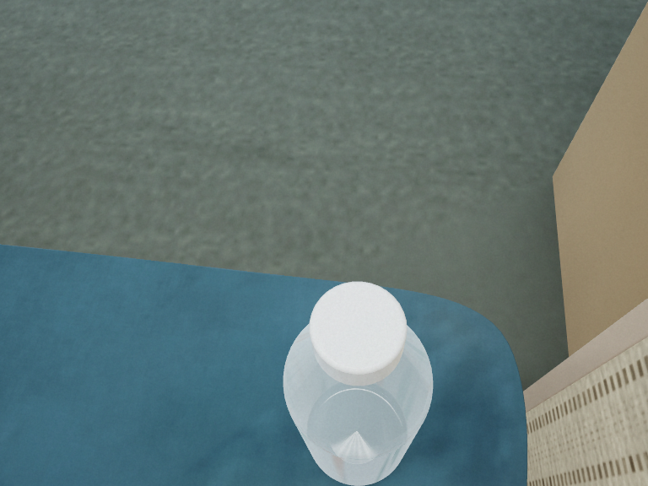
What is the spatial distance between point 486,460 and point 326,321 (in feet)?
0.635

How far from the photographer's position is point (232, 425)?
0.998 ft

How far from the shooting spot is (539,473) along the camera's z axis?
706 millimetres

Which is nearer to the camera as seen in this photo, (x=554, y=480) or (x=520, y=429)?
(x=520, y=429)

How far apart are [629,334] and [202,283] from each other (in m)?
0.397

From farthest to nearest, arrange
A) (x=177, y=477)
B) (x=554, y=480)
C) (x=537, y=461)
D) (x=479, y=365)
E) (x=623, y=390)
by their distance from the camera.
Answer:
1. (x=537, y=461)
2. (x=554, y=480)
3. (x=623, y=390)
4. (x=479, y=365)
5. (x=177, y=477)

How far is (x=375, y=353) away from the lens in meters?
0.143

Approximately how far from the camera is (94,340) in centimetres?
33.6

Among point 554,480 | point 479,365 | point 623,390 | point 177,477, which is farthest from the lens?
point 554,480

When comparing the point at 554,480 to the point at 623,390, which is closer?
the point at 623,390

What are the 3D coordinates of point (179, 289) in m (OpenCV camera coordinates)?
(-0.100, 0.032, 0.352)

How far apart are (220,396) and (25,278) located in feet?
0.565

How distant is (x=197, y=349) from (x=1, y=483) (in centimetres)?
13.2

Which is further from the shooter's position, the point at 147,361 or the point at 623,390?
the point at 623,390

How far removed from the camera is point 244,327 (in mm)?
335

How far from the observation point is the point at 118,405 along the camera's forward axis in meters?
0.314

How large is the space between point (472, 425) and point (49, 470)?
0.249m

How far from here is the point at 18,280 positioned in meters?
0.362

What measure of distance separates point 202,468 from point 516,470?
0.584 ft

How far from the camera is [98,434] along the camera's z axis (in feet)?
1.003

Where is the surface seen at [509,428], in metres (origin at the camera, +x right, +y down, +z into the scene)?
(0.108, 0.108, 0.295)

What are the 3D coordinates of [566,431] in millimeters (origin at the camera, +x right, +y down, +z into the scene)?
(296, 230, 619)

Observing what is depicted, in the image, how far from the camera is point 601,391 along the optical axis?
1.754 feet
